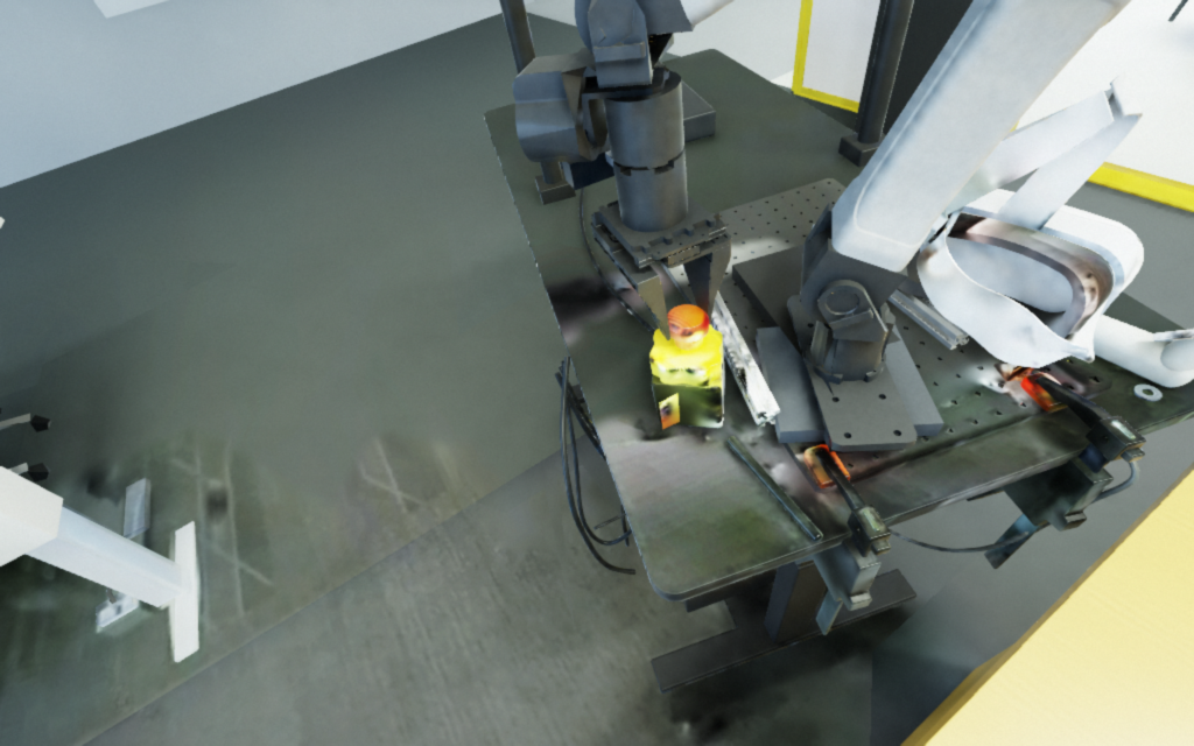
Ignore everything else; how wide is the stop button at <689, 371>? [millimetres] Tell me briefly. The stop button at <689, 371> is approximately 68 mm in width.
